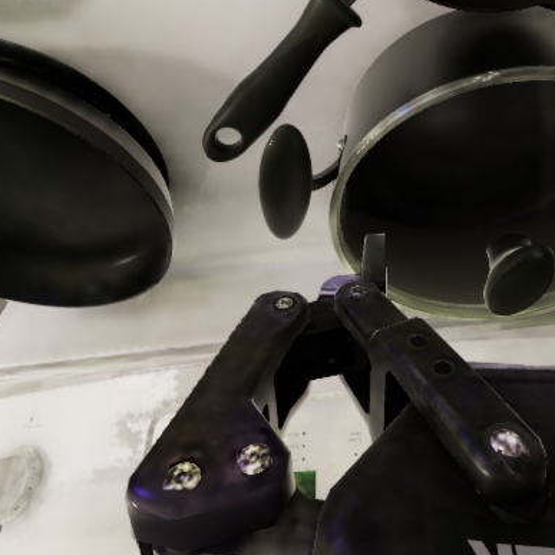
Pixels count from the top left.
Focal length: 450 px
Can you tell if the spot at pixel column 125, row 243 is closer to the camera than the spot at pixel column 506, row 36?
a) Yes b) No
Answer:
b
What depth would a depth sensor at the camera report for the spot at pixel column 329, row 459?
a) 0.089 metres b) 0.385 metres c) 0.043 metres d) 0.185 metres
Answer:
b
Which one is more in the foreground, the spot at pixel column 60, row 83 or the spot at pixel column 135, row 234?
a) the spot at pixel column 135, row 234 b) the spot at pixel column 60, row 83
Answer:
b
